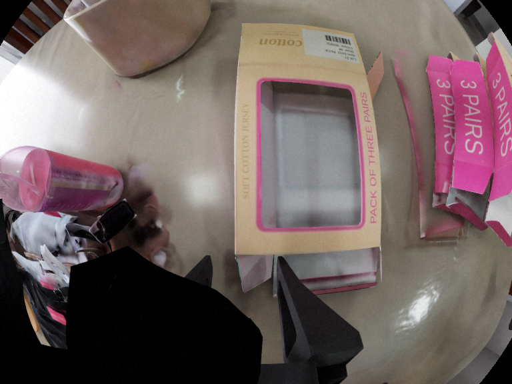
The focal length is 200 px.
how much do we translate the arm in the plane at right angles to the fingers to target the cardboard box at pixel 475,152
[mm] Reply in plain English.
The offset is 216 millimeters to the right and 82 millimeters up.
Tell me how to nudge the arm so it's aiming right at the spot at pixel 260,149. [mm] Reply in plain English.
10 millimeters to the right and 68 millimeters up, then it's aligned.
In image space from the wrist cam, does the gripper go up or down toward the spot at pixel 374,200? Reply in plain English.
Up from the camera's view.
I'm aiming for the open box at pixel 290,144: left or right from here? Reply in plain English.
right
Camera-to-cardboard box at pixel 475,152 range, in mm? Reply in plain English.
It's roughly 109 millimeters from the lens.
Lining up with the spot at pixel 179,6 — what's the left/right and up/down move for the gripper, in mm? Reply in plain English.
Shift it 59 millimeters to the left and 188 millimeters up.
